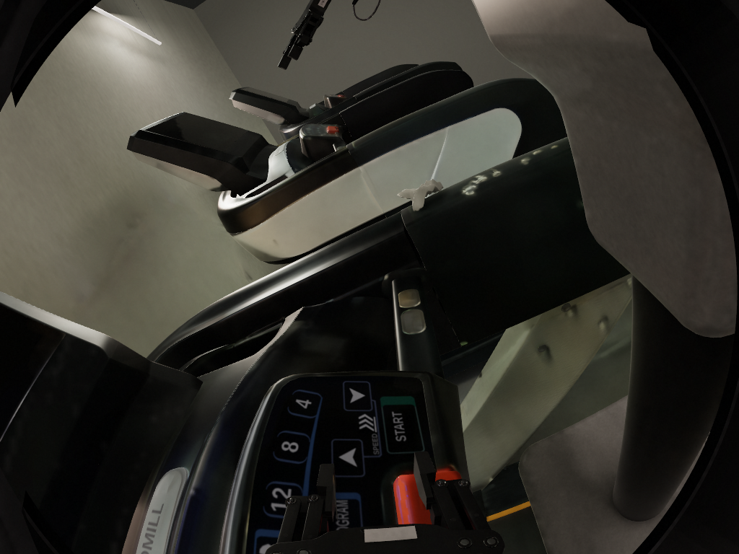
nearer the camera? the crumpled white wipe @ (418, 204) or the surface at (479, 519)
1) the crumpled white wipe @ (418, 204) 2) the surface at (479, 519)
2

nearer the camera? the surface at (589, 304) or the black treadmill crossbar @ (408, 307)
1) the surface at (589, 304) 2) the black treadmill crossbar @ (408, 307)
2

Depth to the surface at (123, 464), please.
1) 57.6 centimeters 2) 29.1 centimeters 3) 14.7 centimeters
2

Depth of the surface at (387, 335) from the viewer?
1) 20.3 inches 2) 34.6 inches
1

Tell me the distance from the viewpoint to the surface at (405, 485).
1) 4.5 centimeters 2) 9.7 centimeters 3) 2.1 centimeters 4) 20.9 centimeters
4

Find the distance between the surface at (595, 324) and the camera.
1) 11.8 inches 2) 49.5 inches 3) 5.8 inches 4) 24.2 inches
4

